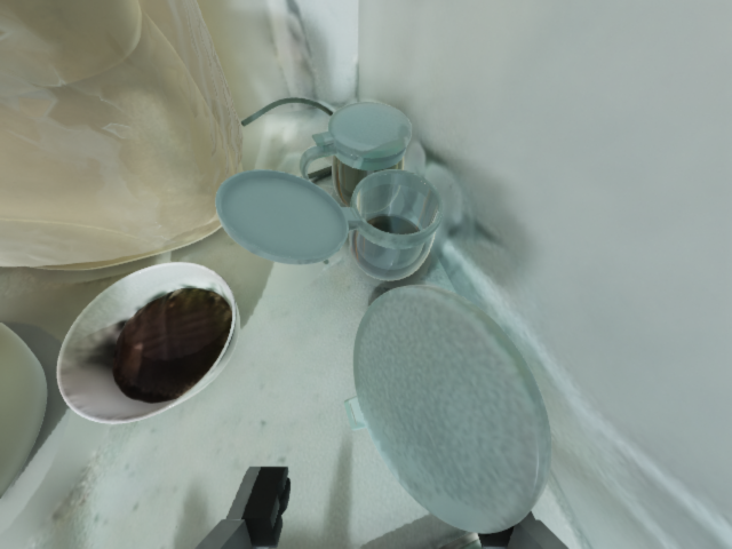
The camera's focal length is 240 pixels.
**Question:** Distance, the seasoning jar at (440,443) to the dark cord at (267,108) in centimeters? Leave out the unit.
**Answer:** 44.2

**Question:** What's farther from the viewpoint: the dark cord at (267,108) or the clear teal-lidded jar at (291,228)?
**Answer:** dark cord

**Question:** What distance separates the seasoning jar at (440,443) from the camera in centimeters? Leave out the unit.
**Answer:** 8.4

**Question:** I'd like the distance from the camera to the spot at pixel (501,472). Use centimeters. Leave out the unit.
**Answer:** 6.8

**Question:** Is it the spot at pixel (387,142) or the spot at pixel (475,397) that's farther from the camera?
**Answer:** spot at pixel (387,142)

**Question:** Taking 31 cm as the threshold, is the spot at pixel (244,190) beyond it from the camera? Yes or no?
**Answer:** no

**Question:** Camera-wise, the spot at pixel (455,337) or the spot at pixel (66,345), which is closer?
**Answer:** spot at pixel (455,337)

